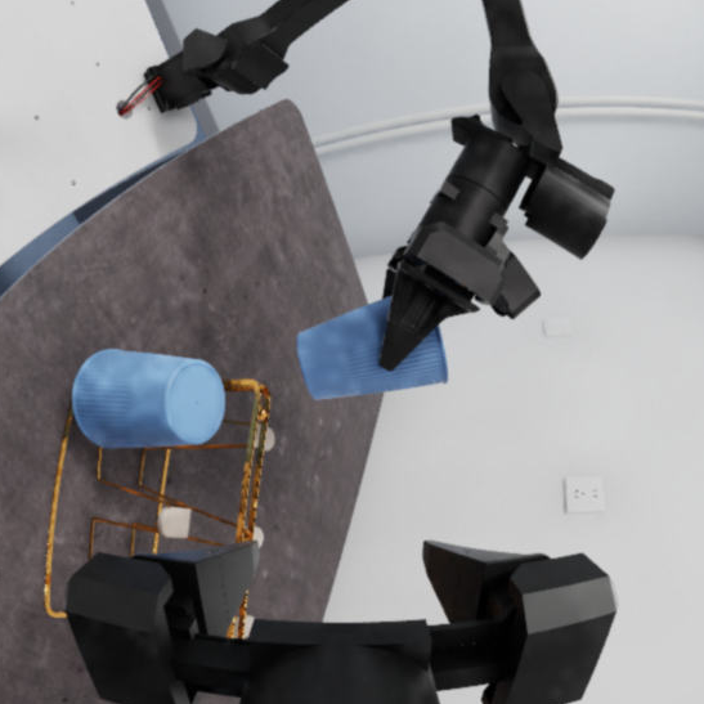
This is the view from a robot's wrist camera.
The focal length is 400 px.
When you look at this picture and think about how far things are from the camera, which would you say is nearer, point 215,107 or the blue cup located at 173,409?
the blue cup located at 173,409
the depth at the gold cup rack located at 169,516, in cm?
22.4 centimeters
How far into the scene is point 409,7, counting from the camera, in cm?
104.1 centimeters
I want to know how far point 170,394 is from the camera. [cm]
23.6 centimeters
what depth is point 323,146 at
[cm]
147.4 centimeters
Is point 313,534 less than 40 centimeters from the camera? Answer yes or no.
no
